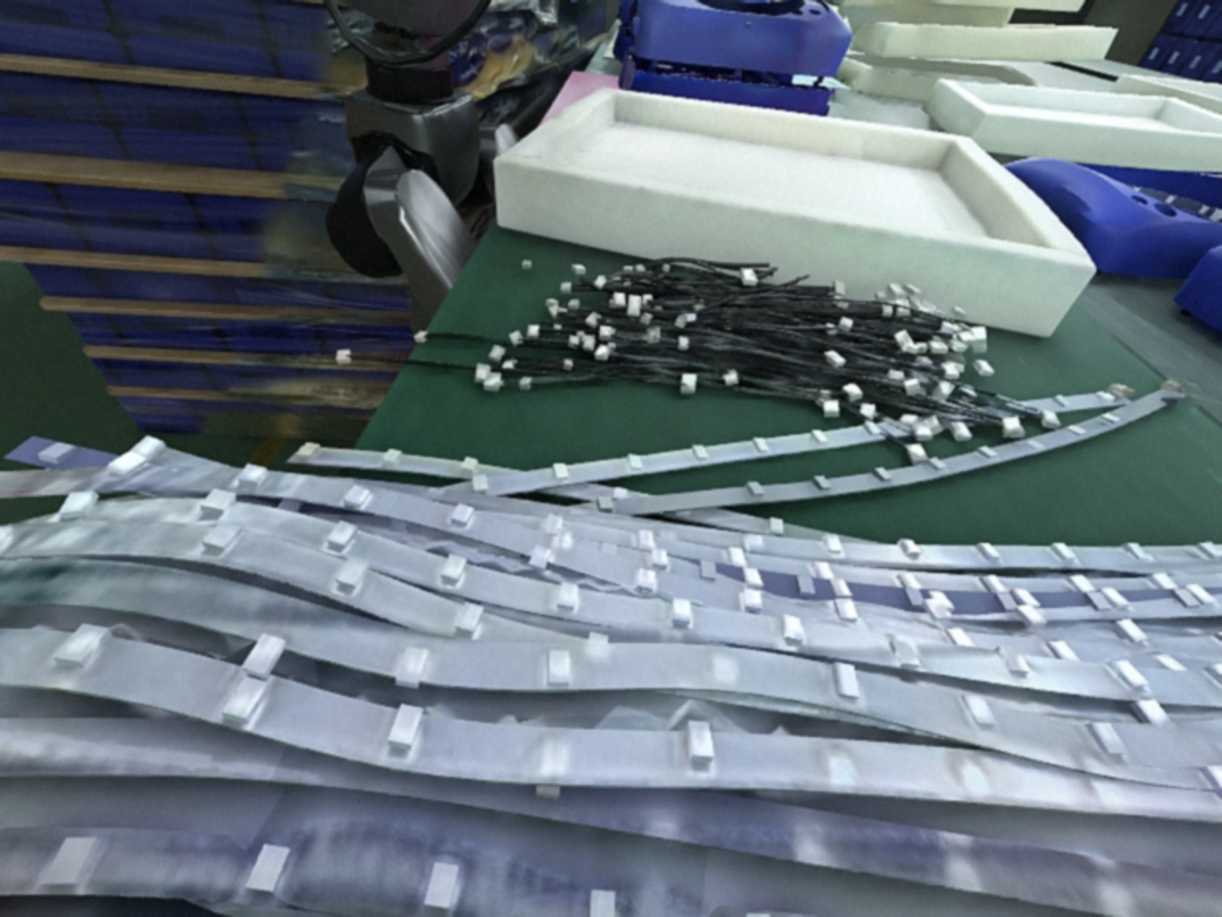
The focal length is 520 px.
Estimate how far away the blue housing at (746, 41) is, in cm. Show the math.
Real span: about 22.1 cm
Edge pixels: (635, 41), (851, 41)
Apparent span = 851 - 635 = 216 px
Depth = focal length * real span / apparent span = 520 * 22.1 / 216 = 53.2 cm
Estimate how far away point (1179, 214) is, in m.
0.40
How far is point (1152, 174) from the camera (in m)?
0.50
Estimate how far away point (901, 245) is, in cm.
29.1
